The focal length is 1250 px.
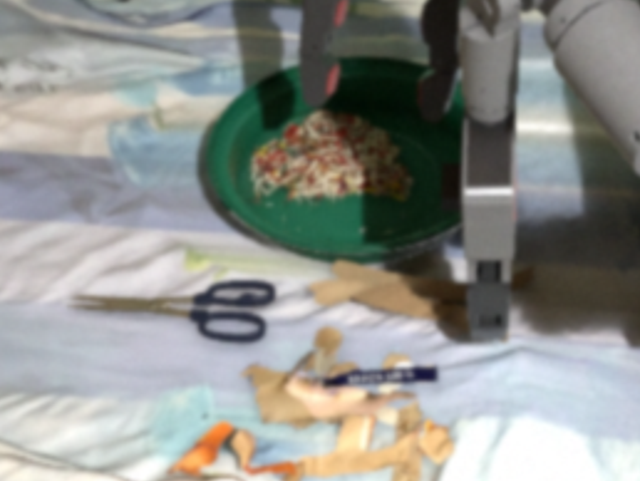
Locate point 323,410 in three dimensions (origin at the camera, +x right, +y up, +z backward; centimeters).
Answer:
(0.4, -18.2, -132.4)

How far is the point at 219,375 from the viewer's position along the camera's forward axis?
1.368 m

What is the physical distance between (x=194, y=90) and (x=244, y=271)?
0.353m

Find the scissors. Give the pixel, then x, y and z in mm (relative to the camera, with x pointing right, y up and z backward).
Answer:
[207,298], at (-130, -68, -1433)

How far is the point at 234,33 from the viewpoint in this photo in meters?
1.780

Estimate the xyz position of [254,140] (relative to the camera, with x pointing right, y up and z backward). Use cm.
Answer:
(-8.5, 12.9, -162.5)

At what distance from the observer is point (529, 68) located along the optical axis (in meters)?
1.700

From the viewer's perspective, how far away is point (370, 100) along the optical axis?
1668mm

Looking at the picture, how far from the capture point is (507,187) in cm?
106.0

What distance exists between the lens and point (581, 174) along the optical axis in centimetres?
156.0

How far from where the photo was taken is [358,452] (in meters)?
1.281

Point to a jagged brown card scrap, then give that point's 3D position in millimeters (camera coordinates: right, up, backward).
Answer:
[355, 291], at (41, -59, -1421)

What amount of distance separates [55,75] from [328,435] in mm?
739

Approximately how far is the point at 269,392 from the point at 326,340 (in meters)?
0.095

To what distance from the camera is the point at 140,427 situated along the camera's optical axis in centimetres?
132.5
